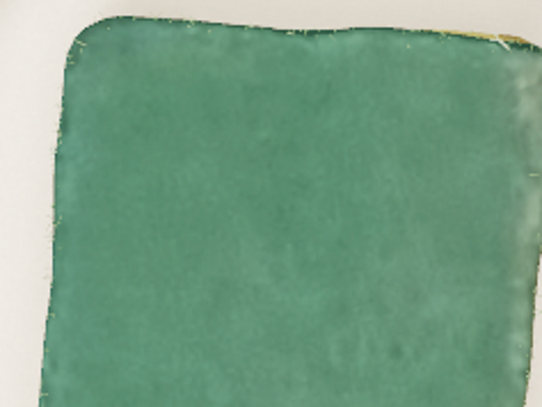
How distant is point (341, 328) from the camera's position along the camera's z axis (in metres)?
0.272

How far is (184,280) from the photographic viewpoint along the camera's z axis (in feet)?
0.887

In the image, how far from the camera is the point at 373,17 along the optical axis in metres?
0.296

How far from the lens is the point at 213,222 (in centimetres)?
27.0

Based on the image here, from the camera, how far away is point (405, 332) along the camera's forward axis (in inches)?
10.76

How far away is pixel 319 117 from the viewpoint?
269mm

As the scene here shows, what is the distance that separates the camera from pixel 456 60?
26.9 cm
